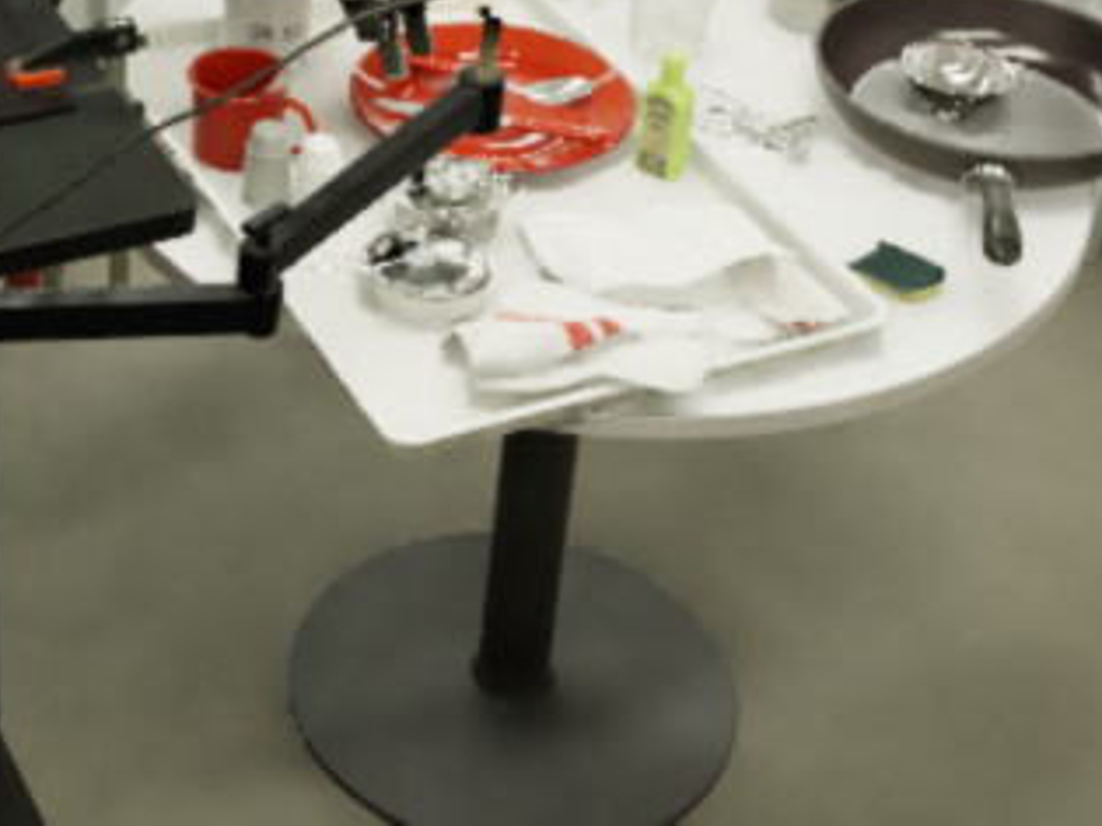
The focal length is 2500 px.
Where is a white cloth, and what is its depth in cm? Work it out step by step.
Location: (781, 299)
Edge pixels: (535, 261), (814, 278)
Size in the image = √((814 - 535)² + (278 - 261)²) = 280 px
Physical size ≈ 22.9 cm
Depth = focal length · physical size / size in the image = 2500 · 22.9 / 280 = 204.5 cm
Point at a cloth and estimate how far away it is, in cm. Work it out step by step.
Location: (540, 351)
Edge pixels: (447, 334), (723, 339)
Size in the image = √((723 - 447)² + (339 - 334)²) = 276 px
Physical size ≈ 22.0 cm
Depth = focal length · physical size / size in the image = 2500 · 22.0 / 276 = 199.3 cm
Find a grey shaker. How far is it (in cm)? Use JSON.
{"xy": [264, 183], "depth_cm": 210.2}
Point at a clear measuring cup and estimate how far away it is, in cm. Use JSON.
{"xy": [662, 1], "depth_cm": 229.9}
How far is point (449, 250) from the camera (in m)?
2.018
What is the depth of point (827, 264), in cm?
203.7
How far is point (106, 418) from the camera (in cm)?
304.4
